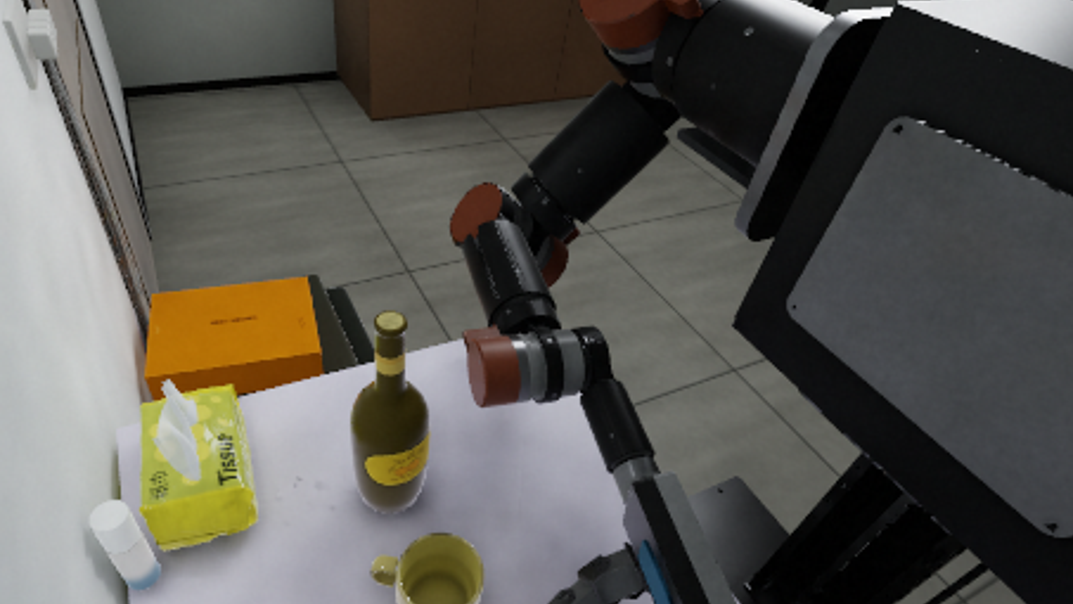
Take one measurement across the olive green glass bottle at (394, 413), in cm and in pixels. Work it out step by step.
Real size: about 7.8 cm
Endpoints: (350, 413), (428, 413)
Apparent size = 428 - 350 = 78 px
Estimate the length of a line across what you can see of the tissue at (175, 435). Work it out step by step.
Real size: about 8.9 cm
Endpoints: (172, 383), (178, 470)
Apparent size = sqrt((178 - 172)^2 + (470 - 383)^2) = 87 px
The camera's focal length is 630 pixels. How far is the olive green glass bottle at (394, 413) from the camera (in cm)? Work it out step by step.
Depth = focal length * real size / apparent size = 630 * 7.8 / 78 = 63.0 cm
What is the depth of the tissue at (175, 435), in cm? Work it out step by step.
Depth = focal length * real size / apparent size = 630 * 8.9 / 87 = 64.4 cm
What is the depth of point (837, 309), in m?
0.475
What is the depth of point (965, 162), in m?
0.375
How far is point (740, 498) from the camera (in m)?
1.214
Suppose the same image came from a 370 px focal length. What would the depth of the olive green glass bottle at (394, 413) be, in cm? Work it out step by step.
Depth = focal length * real size / apparent size = 370 * 7.8 / 78 = 37.0 cm
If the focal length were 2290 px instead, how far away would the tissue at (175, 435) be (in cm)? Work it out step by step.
Depth = focal length * real size / apparent size = 2290 * 8.9 / 87 = 234.3 cm
